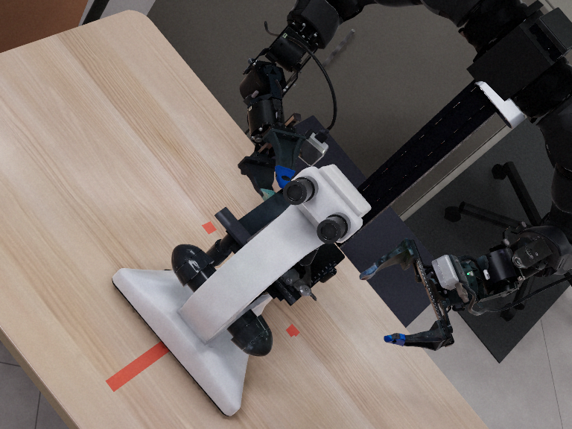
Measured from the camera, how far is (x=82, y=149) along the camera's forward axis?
145.6cm

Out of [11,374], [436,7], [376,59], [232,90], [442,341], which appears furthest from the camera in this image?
[232,90]

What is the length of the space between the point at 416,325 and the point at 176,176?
1.363m

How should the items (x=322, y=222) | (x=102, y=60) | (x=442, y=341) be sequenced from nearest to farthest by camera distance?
(x=322, y=222) < (x=442, y=341) < (x=102, y=60)

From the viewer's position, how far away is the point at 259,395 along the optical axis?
1.387 metres

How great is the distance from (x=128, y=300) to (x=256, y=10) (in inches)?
46.97

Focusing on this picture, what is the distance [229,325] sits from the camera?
134.1 cm

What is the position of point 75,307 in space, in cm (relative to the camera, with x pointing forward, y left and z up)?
(130.6, 30.1, -13.4)

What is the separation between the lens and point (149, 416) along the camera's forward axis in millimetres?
1277

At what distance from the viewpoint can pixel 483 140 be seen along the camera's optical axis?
2.064 meters

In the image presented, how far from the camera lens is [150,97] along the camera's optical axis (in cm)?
158.7

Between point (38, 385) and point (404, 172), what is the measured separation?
69.4cm

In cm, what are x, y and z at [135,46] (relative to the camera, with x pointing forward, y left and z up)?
(163.3, 26.8, 30.0)

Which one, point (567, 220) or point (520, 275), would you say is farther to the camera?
point (567, 220)

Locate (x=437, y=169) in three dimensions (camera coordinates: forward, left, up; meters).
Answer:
(2.173, -0.361, 0.107)

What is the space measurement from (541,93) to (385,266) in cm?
33.7

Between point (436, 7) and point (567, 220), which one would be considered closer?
point (436, 7)

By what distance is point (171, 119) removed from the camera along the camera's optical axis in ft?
5.205

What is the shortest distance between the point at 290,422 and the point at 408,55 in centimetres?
102.2

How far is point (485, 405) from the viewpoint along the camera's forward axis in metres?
2.674

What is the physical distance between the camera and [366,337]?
1.556 meters

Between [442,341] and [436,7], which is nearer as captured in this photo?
[442,341]

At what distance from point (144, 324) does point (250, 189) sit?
13.93 inches
